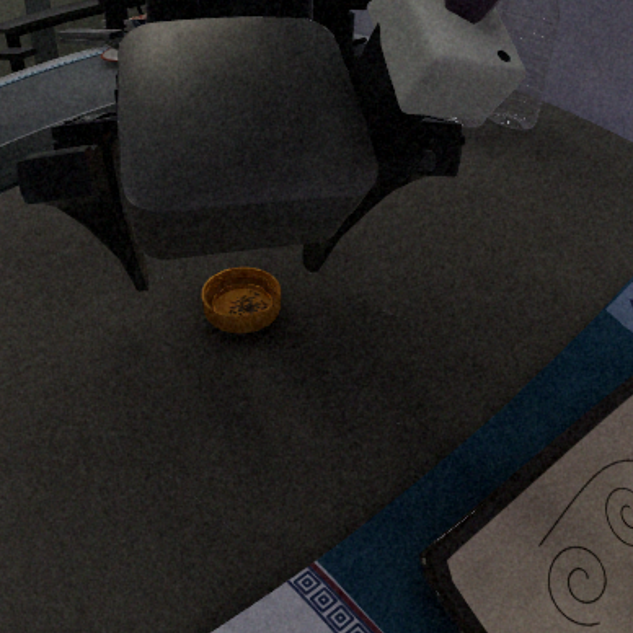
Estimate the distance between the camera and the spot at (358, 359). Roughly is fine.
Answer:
Roughly 23 cm
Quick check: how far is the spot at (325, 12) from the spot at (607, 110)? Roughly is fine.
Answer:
Roughly 46 cm
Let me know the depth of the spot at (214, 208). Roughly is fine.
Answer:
Roughly 7 cm
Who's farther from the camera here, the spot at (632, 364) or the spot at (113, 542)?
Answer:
The spot at (632, 364)
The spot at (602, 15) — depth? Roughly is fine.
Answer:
Roughly 57 cm
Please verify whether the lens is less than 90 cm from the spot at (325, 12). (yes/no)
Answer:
Yes
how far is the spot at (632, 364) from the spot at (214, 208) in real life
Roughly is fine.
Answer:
Roughly 26 cm
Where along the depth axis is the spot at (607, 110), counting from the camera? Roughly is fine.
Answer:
Roughly 65 cm
